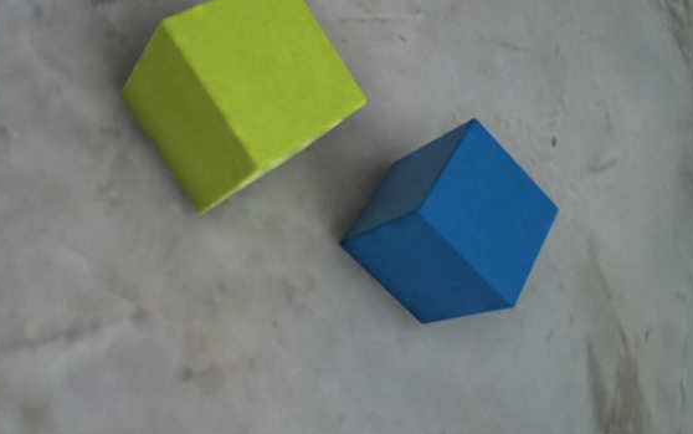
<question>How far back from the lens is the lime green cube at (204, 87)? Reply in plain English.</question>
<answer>10.5 cm.</answer>
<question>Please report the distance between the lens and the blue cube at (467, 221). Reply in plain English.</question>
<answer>About 12.9 cm.</answer>
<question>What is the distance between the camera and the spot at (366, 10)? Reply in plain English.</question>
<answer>Its depth is about 17.2 cm.</answer>
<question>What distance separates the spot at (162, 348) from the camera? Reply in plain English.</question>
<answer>Roughly 11.8 cm from the viewpoint.</answer>
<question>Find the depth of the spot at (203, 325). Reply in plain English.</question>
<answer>Somewhere near 12.4 cm.</answer>
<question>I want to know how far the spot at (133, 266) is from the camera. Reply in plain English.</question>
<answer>Somewhere near 11.9 cm.</answer>
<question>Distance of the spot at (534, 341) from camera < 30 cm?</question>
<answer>Yes</answer>
